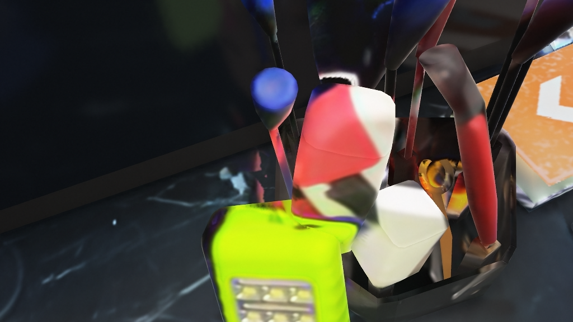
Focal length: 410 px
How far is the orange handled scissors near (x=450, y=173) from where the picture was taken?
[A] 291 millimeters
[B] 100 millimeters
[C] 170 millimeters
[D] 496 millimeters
A
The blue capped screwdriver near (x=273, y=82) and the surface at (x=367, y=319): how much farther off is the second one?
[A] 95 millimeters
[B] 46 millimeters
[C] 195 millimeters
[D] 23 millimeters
A
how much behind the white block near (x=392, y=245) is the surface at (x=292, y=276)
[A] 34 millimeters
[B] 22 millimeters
A
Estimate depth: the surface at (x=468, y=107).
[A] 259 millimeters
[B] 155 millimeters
B
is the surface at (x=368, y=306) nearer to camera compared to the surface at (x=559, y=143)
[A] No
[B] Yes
B
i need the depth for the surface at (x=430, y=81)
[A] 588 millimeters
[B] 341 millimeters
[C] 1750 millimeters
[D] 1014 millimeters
B
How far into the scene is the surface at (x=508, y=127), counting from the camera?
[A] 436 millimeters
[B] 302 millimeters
B
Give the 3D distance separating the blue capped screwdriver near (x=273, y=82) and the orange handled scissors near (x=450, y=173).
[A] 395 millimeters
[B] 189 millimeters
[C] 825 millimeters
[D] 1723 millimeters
B
